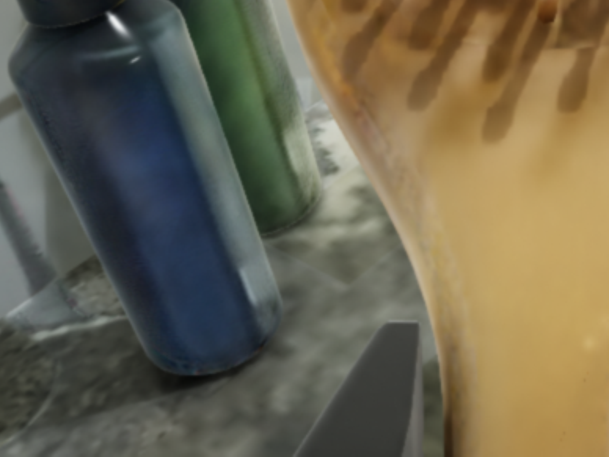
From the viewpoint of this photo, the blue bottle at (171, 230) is 34.4 centimeters away.
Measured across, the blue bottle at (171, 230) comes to 4.6 centimeters.
